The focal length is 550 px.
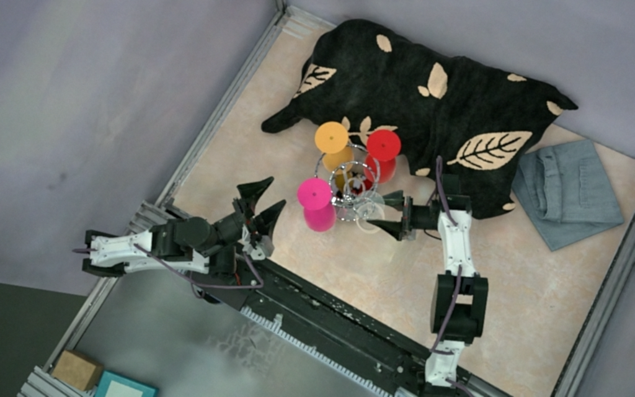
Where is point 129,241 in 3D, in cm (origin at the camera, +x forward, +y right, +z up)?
(115.8, -39.7, -9.1)

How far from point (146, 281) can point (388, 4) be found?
0.984 meters

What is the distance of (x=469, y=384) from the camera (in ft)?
4.491

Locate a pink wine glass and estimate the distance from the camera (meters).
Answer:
[319,208], 1.243 meters

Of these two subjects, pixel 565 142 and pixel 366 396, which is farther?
pixel 565 142

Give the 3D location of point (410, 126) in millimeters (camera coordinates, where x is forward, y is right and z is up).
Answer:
(1369, 232, 179)

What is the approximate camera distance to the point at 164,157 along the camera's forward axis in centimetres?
154.1

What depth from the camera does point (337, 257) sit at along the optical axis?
1.460m

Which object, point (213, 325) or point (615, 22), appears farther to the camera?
point (213, 325)

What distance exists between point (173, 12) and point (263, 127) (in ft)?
1.280

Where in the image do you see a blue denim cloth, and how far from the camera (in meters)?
[569, 194], 1.419 meters

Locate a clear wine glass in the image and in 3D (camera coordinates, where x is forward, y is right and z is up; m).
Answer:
(374, 208), at (1.216, 0.126, -0.023)

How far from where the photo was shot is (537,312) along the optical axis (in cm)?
136.9

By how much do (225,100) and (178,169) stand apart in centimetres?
25.1

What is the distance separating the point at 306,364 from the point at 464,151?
67.0 centimetres

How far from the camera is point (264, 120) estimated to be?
152.6 centimetres

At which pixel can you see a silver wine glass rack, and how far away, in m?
(350, 182), 1.485 m

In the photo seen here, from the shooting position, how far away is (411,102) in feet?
4.421

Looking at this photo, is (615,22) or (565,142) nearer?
(615,22)

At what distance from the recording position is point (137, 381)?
141.7 centimetres

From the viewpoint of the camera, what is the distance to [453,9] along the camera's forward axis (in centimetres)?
129.8

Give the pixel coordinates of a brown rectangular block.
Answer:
[75, 364]
